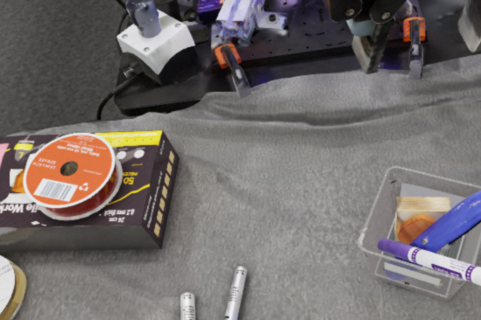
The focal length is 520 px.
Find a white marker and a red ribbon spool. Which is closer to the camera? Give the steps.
White marker: at (448, 266), depth ≈ 44.8 cm
Red ribbon spool: at (58, 170), depth ≈ 56.2 cm
Comparison: 44.8 < 56.2
Answer: white marker
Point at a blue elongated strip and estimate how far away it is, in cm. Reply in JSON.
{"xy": [466, 209], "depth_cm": 48.0}
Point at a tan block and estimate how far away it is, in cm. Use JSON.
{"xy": [406, 229], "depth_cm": 52.1}
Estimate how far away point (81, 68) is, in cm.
191.0
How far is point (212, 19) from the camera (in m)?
0.779
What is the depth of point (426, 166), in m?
0.602
